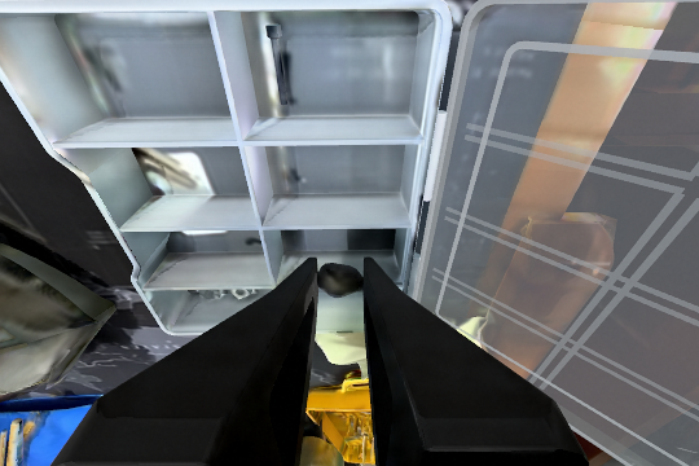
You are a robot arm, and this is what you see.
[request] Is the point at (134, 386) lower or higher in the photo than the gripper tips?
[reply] In the photo, the point at (134, 386) appears lower than the gripper tips.
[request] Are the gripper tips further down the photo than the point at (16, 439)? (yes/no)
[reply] No.
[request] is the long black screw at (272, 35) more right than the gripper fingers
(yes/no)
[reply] no
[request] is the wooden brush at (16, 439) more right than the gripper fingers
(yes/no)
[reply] no
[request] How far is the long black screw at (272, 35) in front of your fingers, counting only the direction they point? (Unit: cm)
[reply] 1.5cm along the approach axis.
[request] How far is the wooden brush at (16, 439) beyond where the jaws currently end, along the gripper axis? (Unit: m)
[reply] Roughly 0.013m.
